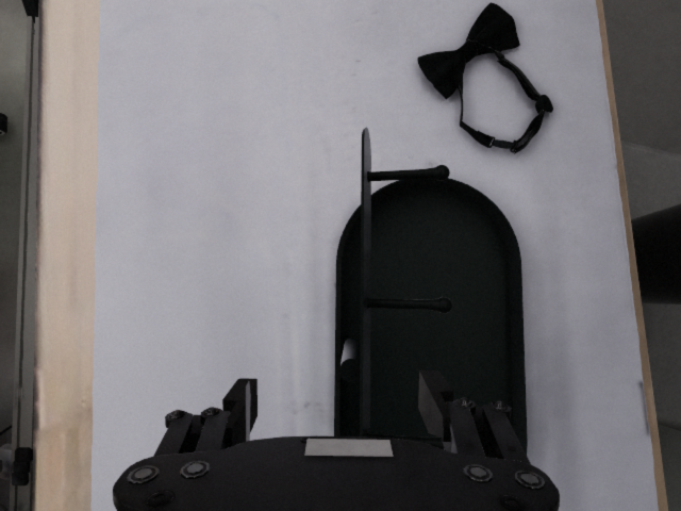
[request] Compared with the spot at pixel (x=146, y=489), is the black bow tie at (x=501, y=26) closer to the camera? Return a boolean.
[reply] False
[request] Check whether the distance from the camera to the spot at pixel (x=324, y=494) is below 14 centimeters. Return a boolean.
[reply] True
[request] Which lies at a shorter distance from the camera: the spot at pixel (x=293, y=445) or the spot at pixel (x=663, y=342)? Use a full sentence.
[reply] Between the spot at pixel (x=663, y=342) and the spot at pixel (x=293, y=445), the nearer to the camera turns out to be the spot at pixel (x=293, y=445).
